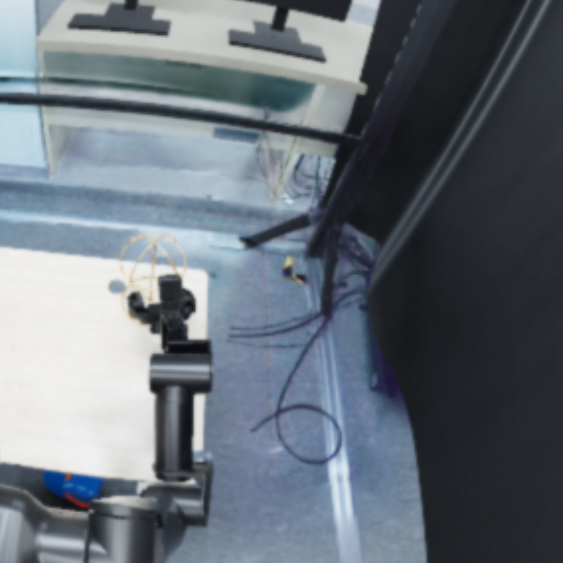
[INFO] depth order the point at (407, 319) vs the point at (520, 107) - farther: point at (407, 319)
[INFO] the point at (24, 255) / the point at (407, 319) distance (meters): 1.47
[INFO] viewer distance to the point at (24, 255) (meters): 1.15
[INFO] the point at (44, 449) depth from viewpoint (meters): 0.89
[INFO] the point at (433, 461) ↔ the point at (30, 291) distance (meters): 1.59
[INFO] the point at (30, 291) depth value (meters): 1.09
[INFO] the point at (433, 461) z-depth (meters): 1.70
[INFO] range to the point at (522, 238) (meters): 1.33
